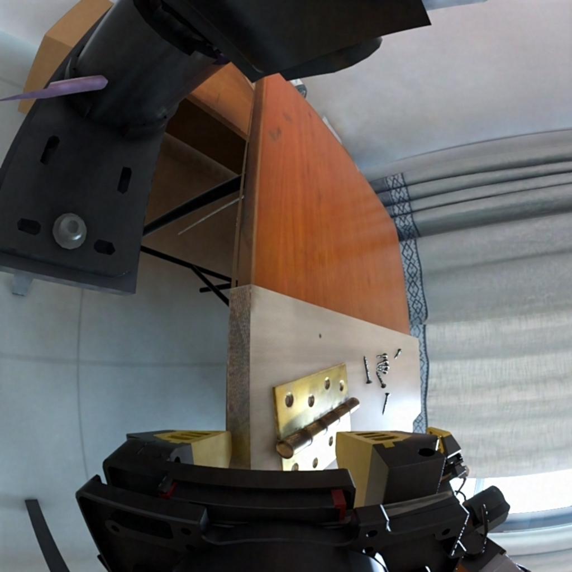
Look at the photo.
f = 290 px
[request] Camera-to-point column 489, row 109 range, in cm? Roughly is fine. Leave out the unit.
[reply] 83
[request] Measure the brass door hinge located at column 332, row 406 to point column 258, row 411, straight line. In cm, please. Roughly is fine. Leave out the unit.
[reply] 8
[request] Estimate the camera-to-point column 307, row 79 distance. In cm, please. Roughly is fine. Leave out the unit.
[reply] 85
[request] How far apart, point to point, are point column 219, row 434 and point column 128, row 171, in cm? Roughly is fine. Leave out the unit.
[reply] 13
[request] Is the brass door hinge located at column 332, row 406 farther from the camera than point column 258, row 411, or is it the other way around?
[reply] brass door hinge located at column 332, row 406
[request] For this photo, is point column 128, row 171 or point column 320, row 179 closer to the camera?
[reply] point column 128, row 171
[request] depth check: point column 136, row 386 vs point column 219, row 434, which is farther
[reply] point column 136, row 386
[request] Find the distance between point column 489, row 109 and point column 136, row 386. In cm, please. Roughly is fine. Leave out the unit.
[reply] 172
